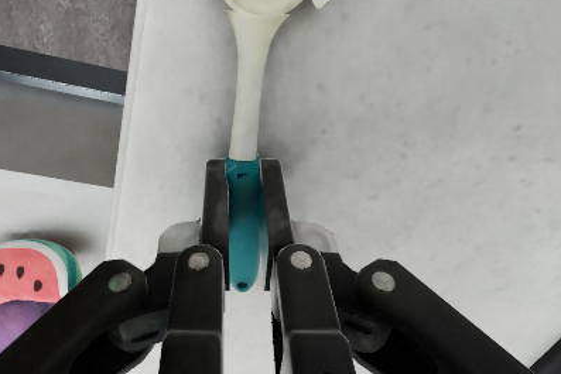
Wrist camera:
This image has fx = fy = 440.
In the photo, the toy watermelon slice @ (33, 275) is found to the left of the gripper.
As far as I can tell, the toy watermelon slice @ (33, 275) is 364 mm from the camera.
